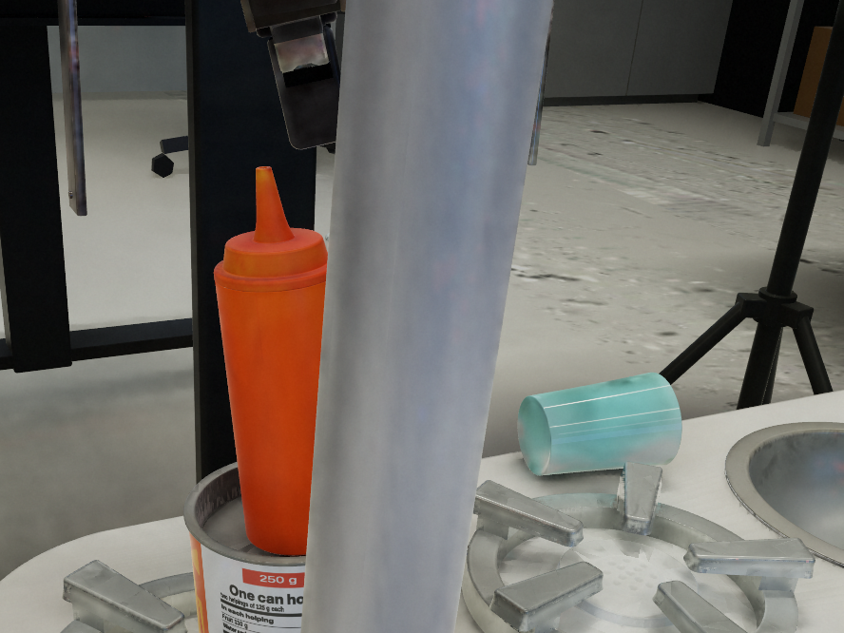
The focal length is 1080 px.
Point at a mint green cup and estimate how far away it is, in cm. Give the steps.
Pixel: (585, 442)
Opposite edges: (518, 430), (681, 417)
Apparent span = √((681 - 518)² + (430 - 417)²) = 164 px
Actual span ≈ 7.8 cm
Depth = focal length × actual span / apparent span = 1080 × 7.8 / 164 = 51.4 cm
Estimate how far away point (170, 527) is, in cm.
46.7
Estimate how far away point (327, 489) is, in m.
0.157
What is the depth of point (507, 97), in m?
0.128
